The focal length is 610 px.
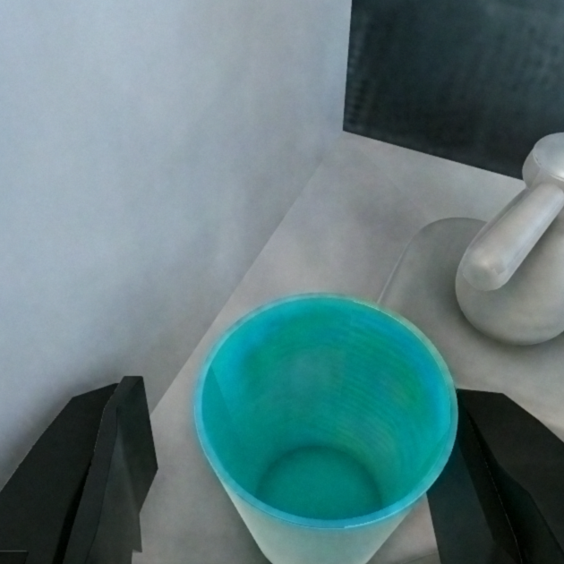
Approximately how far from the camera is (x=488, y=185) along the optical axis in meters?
0.198

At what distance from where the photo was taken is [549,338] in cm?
14.0

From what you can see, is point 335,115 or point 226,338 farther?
point 335,115

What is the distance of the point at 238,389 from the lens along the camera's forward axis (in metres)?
0.112

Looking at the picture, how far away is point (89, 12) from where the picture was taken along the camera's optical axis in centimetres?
8.6

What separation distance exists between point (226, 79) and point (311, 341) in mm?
58

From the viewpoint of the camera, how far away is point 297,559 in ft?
0.345

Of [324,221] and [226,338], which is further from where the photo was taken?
[324,221]

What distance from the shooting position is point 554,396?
13.5cm

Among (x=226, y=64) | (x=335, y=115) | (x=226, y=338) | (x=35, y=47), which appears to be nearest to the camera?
(x=35, y=47)

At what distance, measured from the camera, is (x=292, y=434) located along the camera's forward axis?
13.6 cm

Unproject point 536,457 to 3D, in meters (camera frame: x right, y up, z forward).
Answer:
(0.036, -0.025, 0.086)

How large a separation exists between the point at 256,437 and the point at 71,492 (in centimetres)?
4.8

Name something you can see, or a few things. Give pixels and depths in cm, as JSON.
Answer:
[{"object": "teal cup", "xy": [346, 378], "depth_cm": 12.1}]

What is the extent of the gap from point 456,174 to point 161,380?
0.388ft

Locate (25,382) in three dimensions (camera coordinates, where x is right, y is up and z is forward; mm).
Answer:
(-42, -16, 100)

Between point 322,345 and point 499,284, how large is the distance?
0.110ft

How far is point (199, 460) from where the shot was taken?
14.1 centimetres
